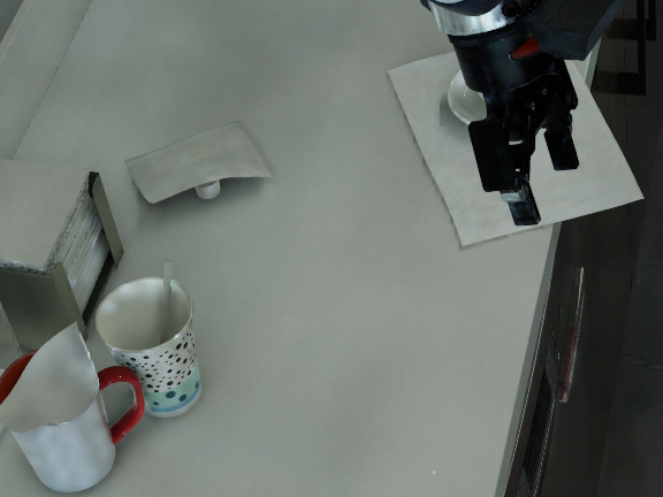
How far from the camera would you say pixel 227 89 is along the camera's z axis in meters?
1.964

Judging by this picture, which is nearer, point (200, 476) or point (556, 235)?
point (200, 476)

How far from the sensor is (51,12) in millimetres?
2002

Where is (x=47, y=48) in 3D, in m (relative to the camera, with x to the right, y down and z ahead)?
(-0.317, -0.223, 2.001)

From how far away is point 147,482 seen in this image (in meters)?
1.607

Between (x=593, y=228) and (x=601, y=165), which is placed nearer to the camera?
(x=601, y=165)

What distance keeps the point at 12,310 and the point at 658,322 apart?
134.0 centimetres

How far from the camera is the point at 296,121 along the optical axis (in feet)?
6.271

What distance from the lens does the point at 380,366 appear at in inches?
65.41

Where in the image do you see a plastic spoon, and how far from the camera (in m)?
(167, 288), 1.618 m

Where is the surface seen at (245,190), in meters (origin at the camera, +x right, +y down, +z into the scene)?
(-0.089, -0.060, 1.849)

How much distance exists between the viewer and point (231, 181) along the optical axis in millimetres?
1862

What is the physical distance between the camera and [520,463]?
1.647 meters

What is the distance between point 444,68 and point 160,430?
54.0 centimetres

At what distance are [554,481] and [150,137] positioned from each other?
0.563m

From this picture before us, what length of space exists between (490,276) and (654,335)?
1.090m

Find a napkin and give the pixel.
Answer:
[56, 390]

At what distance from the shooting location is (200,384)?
5.485ft

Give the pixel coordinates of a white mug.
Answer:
(61, 451)
